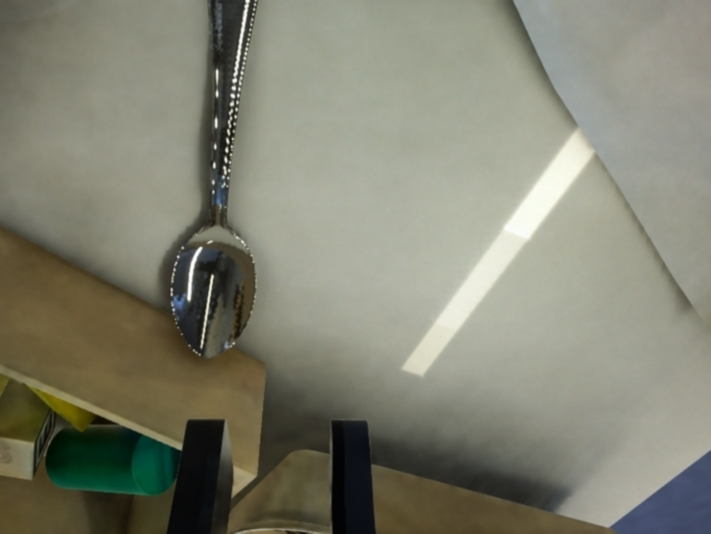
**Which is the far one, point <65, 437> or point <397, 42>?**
Point <65, 437>

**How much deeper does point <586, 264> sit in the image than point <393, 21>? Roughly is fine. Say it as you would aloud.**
Seven centimetres

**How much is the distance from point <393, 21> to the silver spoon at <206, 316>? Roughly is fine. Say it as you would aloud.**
Fourteen centimetres

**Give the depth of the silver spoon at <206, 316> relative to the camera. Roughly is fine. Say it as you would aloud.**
Twenty-five centimetres

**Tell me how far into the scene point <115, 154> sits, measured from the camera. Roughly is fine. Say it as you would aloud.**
Twenty-two centimetres

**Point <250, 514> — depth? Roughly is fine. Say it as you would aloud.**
Twenty-seven centimetres

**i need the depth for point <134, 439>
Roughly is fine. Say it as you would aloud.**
Twenty-five centimetres

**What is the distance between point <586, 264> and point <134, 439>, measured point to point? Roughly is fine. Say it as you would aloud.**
Twenty-one centimetres

